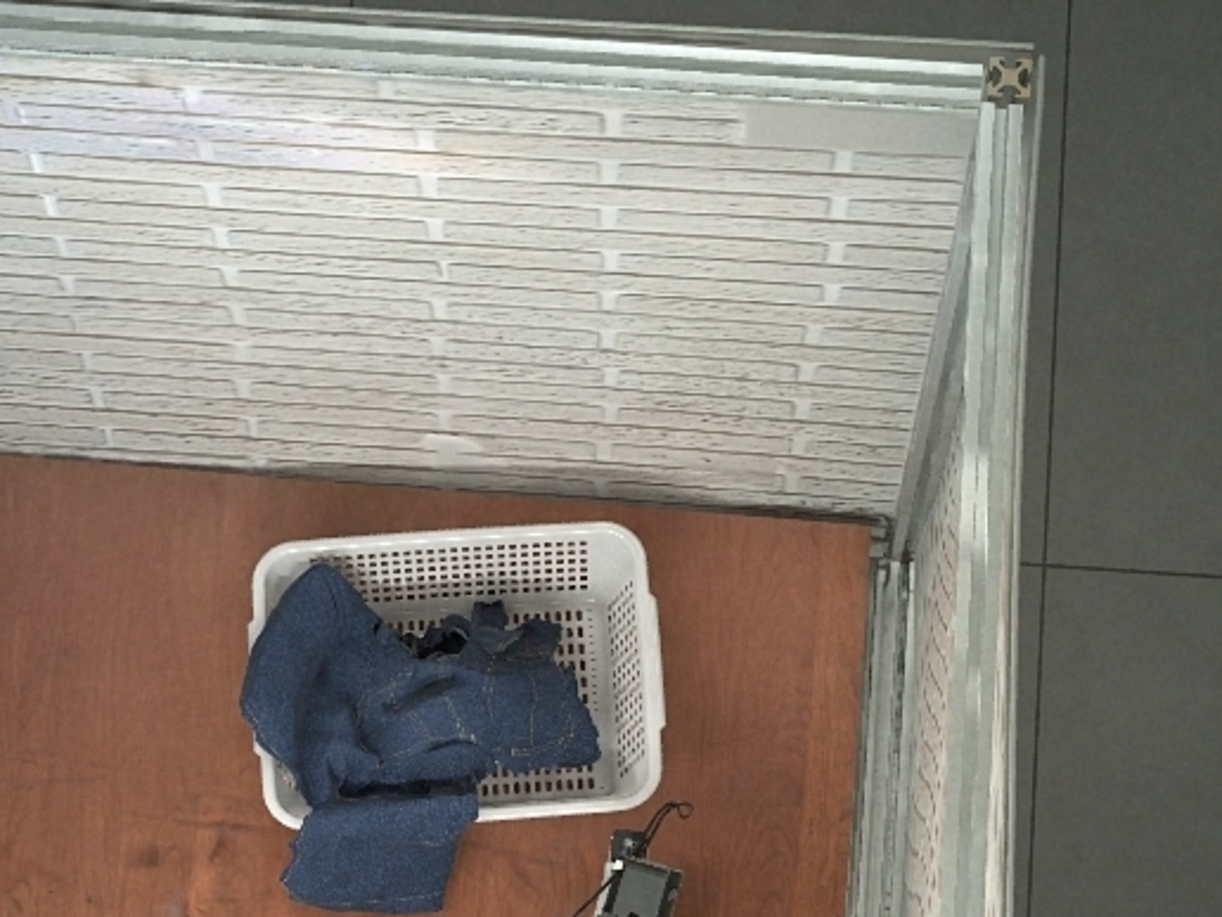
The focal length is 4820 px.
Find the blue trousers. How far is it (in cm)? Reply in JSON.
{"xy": [401, 768], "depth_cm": 422.3}
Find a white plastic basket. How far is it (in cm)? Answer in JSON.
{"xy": [619, 546], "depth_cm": 429.8}
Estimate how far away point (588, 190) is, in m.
3.741
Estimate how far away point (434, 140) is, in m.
3.666
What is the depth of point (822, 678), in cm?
436.1
